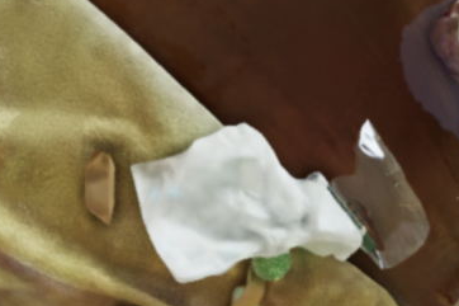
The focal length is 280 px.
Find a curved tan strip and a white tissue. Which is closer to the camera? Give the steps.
Curved tan strip: at (252, 295), depth ≈ 27.0 cm
White tissue: at (269, 210), depth ≈ 22.3 cm
Depths: 22.3 < 27.0
Answer: white tissue
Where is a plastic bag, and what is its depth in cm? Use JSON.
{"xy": [386, 230], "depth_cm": 26.9}
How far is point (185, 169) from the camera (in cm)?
21.0
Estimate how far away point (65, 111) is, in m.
0.193
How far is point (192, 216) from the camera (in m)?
0.223
